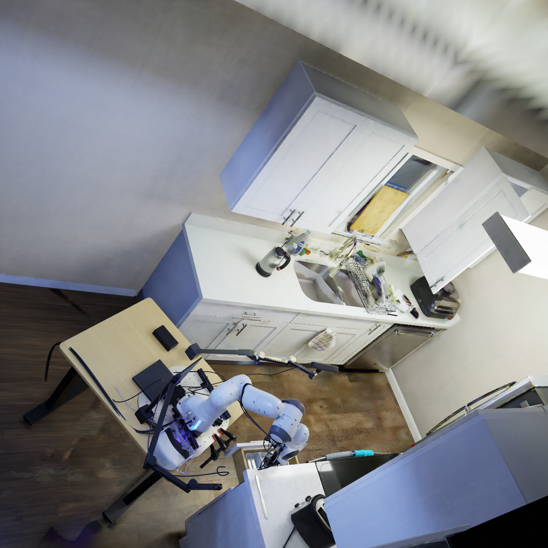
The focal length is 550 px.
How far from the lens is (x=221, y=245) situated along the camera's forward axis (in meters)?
3.934

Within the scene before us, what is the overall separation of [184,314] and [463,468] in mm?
2238

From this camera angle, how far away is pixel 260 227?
4134mm

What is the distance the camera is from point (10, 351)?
355.5cm

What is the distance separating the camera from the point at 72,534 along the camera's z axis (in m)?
3.105

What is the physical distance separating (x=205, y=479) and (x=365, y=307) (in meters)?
1.870

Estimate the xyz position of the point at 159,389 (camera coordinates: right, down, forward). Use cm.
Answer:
(-61.6, 62.0, 293.8)

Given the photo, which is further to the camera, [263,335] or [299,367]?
[263,335]

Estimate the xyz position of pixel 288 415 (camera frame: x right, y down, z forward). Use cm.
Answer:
(6.8, 66.6, 259.0)

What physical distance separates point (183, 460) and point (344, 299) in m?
2.428

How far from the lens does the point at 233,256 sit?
3.936 m

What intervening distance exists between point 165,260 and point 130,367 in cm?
127.5

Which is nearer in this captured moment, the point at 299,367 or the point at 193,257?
the point at 299,367

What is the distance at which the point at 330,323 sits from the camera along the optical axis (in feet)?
14.330

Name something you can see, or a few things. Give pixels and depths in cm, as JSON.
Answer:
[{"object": "door", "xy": [434, 284], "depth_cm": 421.7}]

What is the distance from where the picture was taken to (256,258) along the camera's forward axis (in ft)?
13.333

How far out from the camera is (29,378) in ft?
11.549

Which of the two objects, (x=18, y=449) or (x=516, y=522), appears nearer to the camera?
(x=516, y=522)
